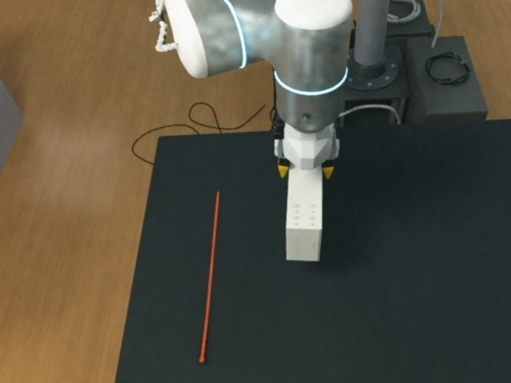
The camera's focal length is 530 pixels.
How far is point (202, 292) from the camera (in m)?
1.08
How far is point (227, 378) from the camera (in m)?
0.97
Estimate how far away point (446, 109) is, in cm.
173.4
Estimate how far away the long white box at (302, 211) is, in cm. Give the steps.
Real size ~ 5.9 cm
Edge pixels: (287, 211), (321, 211)
Size in pixels = 321 - 287 = 34 px
Distance from the camera = focal length * real size / size in pixels = 530 * 5.9 / 34 = 92.0 cm
